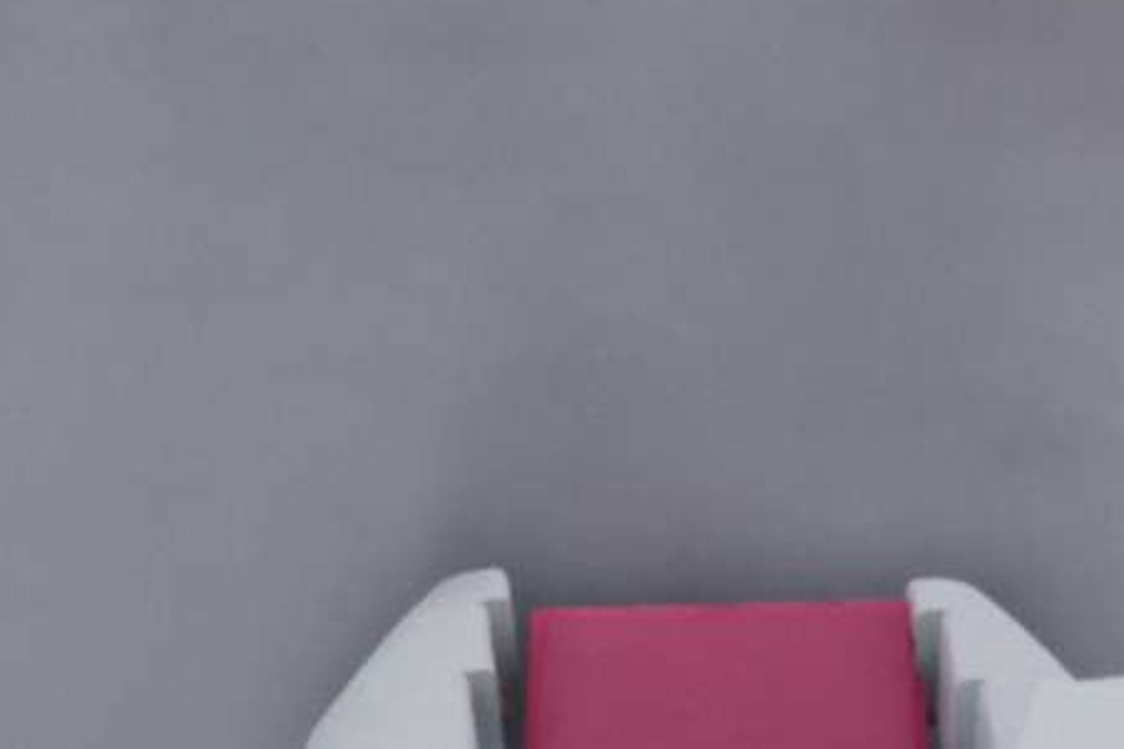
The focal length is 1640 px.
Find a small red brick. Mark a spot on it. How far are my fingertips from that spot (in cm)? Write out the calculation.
Where the fingertips would meet: at (719, 596), depth: about 14.3 cm
Small red brick: at (630, 688), depth: about 13.2 cm
Forward = object depth - fingertip depth = 13.2 - 14.3 = -1.1 cm
Right of the fingertips: about -0.7 cm
Down from the fingertips: about 0.5 cm
Total distance = sqrt(forward^2 + right^2 + down^2) = sqrt((-1.1)^2 + (-0.7)^2 + 0.5^2) = 1.4 cm
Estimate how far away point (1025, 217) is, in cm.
17.9
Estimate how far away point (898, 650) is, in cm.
13.3
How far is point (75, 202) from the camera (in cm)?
17.9
